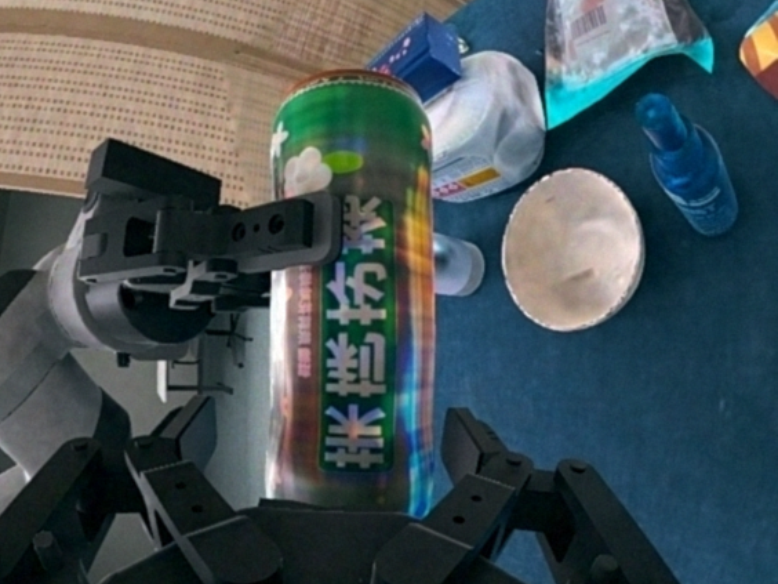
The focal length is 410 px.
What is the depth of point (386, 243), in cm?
12.0
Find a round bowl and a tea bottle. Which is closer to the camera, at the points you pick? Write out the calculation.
Round bowl: at (564, 257), depth: about 29.8 cm
Tea bottle: at (373, 322), depth: about 11.9 cm
Compare the depths: 11.9 < 29.8
Closer to the camera: tea bottle
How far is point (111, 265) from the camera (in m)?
0.130
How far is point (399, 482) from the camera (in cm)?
11.8
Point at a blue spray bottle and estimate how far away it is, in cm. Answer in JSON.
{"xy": [713, 200], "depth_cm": 14.5}
